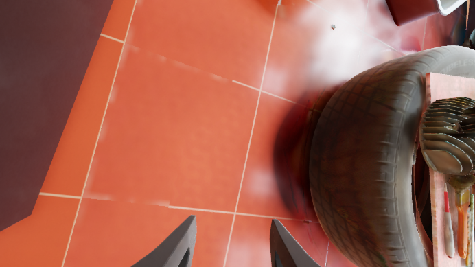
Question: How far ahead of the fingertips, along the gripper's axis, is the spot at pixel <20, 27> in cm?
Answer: 13.0 centimetres.

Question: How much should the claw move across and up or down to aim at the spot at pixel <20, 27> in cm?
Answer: Left by 20.6 centimetres / up by 11.1 centimetres.

